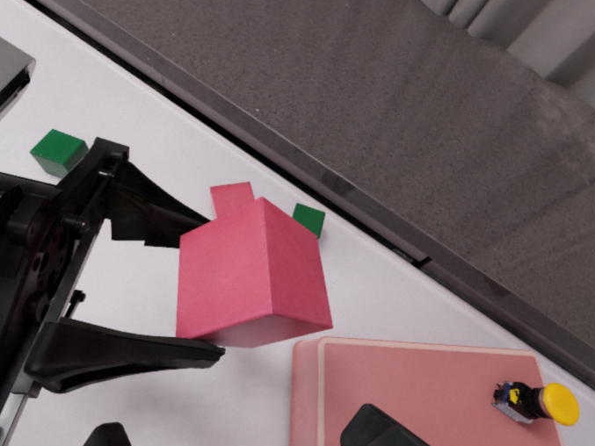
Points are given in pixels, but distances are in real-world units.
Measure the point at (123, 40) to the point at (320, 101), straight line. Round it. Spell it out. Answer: thirty-four centimetres
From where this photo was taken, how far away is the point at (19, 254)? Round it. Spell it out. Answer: twelve centimetres
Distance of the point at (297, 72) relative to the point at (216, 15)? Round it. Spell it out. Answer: nineteen centimetres
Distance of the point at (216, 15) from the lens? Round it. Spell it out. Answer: fifty-nine centimetres
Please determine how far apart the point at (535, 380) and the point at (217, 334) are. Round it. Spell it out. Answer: forty-three centimetres
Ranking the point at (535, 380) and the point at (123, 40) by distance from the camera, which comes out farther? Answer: the point at (123, 40)
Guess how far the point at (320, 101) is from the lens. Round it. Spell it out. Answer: fifty-four centimetres
